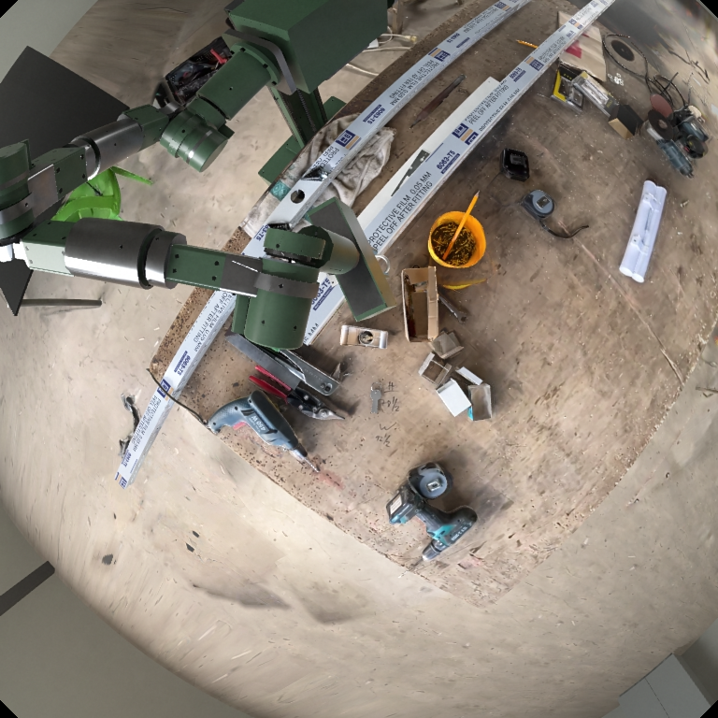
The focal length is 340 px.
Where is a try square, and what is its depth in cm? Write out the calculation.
Pixel: (278, 372)
Edges: (227, 329), (296, 386)
Size in the image = √((296 - 227)² + (386 - 329)²) = 89 px
Physical size ≈ 20.4 cm
Distance = focal length × physical size / size in the image = 340 × 20.4 / 89 = 77.9 cm
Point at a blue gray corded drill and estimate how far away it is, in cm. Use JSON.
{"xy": [272, 428], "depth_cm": 70.8}
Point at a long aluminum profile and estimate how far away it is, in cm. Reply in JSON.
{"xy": [481, 119], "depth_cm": 56.8}
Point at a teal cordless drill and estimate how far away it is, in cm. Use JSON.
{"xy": [444, 529], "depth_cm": 73.2}
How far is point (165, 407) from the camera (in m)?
0.745
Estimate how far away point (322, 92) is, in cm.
145.2
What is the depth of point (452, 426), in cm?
75.2
